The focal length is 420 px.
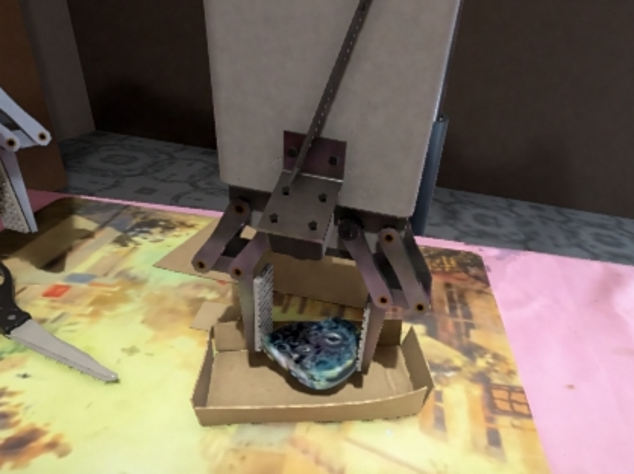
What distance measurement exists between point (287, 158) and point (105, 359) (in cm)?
20.8

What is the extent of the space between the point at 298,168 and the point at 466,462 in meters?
0.197

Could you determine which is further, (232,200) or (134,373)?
(134,373)

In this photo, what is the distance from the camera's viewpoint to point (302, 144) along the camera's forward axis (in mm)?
191

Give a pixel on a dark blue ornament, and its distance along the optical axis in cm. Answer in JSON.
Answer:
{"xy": [291, 350], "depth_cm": 26.2}

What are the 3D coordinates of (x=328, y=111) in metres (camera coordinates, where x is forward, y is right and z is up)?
(0.184, 0.007, 0.051)

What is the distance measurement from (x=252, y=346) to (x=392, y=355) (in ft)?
0.350

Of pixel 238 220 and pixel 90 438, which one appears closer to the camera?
pixel 238 220

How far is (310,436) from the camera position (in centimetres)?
25.2

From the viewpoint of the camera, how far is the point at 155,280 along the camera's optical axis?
1.302 feet

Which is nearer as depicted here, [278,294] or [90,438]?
[90,438]

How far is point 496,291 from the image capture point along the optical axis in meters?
0.408

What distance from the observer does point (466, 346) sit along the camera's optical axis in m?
0.328

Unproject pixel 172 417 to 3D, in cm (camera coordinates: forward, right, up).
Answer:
(26.6, -8.4, -11.0)

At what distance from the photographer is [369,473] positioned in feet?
0.751

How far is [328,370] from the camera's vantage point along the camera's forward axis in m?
0.248

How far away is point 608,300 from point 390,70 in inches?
15.26

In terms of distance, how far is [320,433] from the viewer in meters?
0.254
